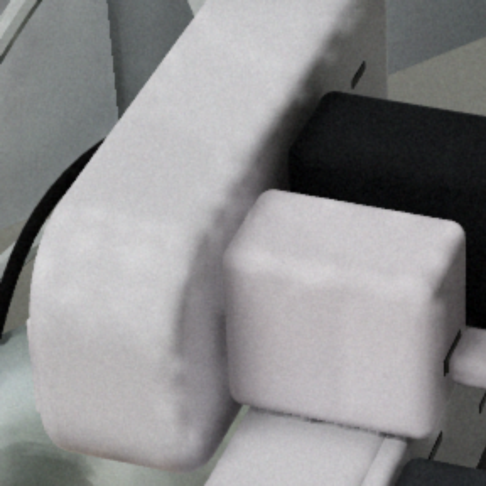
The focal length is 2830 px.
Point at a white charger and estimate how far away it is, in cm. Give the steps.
Position in the image: (326, 328)
Endpoints: (224, 292), (458, 334)
Size in the image = √((458 − 224)² + (334 − 292)²) = 238 px
Physical size ≈ 4.0 cm
Depth = focal length × physical size / size in the image = 2830 × 4.0 / 238 = 47.6 cm
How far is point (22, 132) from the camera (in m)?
0.601
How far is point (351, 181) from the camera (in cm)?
48.5
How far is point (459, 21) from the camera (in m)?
0.663
